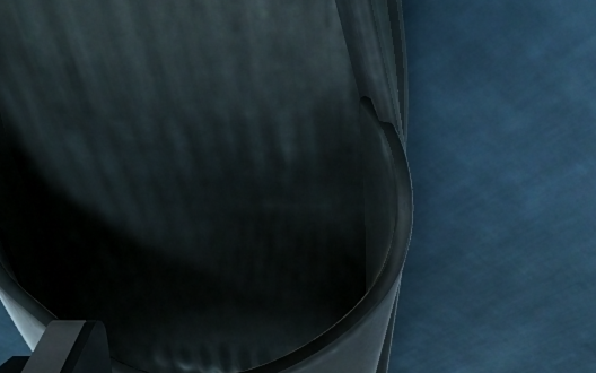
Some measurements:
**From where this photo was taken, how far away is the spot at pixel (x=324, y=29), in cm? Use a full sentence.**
The z-distance from the camera to the spot at pixel (x=324, y=29) is 17.0 centimeters.

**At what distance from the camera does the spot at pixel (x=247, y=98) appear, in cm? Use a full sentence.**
The spot at pixel (x=247, y=98) appears at a camera distance of 18.5 centimeters.

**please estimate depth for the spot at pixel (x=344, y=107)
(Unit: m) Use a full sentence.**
From where the picture was taken, the spot at pixel (x=344, y=107) is about 0.184 meters away.

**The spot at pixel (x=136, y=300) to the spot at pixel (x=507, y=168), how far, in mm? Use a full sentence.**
A string stretched from the spot at pixel (x=136, y=300) to the spot at pixel (x=507, y=168) would measure 114 millimeters.

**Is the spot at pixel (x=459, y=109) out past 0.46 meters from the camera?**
nope

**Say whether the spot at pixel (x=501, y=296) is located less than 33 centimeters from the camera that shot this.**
yep

